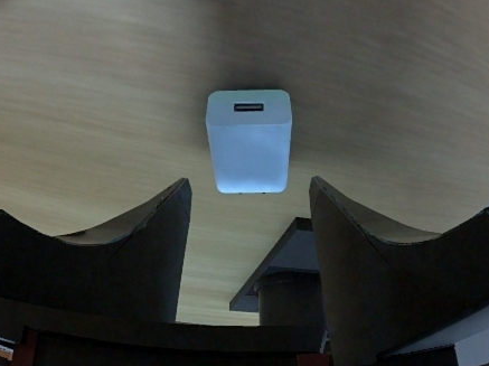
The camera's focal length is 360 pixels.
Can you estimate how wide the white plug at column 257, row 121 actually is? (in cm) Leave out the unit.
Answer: 3.4
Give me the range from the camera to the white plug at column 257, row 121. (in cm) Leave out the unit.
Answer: 14.4
